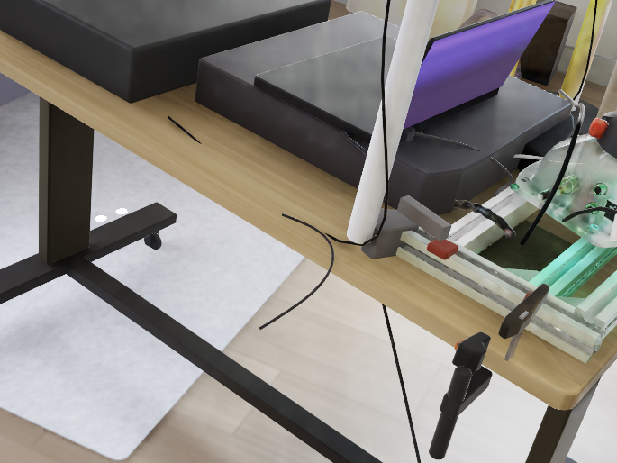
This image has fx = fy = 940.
[request] What's nearer the camera in this picture, the spot at pixel (313, 221) or the spot at pixel (595, 332)?
[reply] spot at pixel (595, 332)
[request] What's nearer the camera in this picture, the spot at pixel (196, 340) or the laptop near (498, 45)?
[reply] laptop near (498, 45)
[request] What's nearer the camera in this picture, the spot at pixel (141, 377) or the spot at pixel (441, 103)?
[reply] spot at pixel (441, 103)
